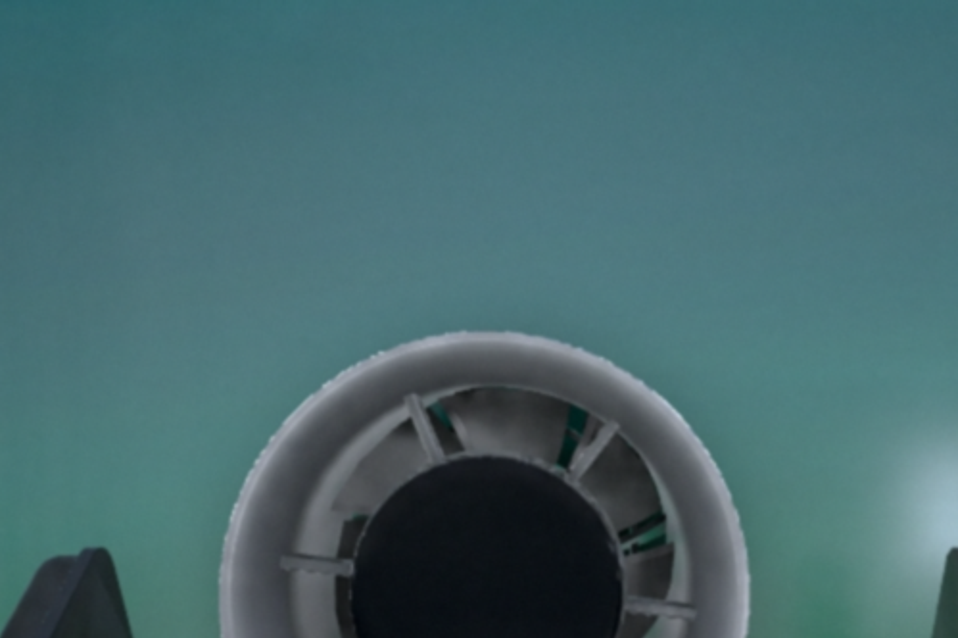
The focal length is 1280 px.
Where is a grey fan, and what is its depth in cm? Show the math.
Position in the image: (429, 637)
Endpoints: (222, 549), (744, 549)
Size in pixels = 744 - 222 = 522 px
Real size ≈ 5.7 cm
Distance from the camera = focal length × real size / size in pixels = 1280 × 5.7 / 522 = 14.0 cm
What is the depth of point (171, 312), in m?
0.206
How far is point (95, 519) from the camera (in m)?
0.201
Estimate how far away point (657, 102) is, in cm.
20.8
